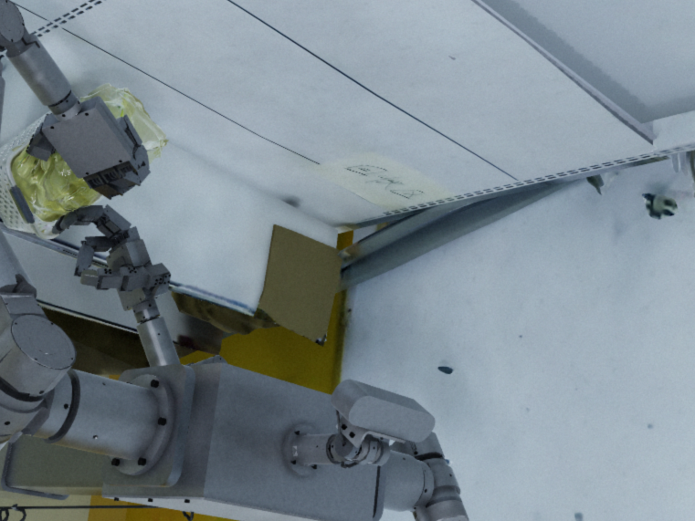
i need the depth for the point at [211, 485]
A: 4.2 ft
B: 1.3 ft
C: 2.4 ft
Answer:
A
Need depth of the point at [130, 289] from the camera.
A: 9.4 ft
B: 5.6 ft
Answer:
B
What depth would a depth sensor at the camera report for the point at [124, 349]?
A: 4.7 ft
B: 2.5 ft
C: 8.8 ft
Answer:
C
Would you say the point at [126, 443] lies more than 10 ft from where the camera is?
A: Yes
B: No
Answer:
B
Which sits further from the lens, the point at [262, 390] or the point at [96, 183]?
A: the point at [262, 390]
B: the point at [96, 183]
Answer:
B
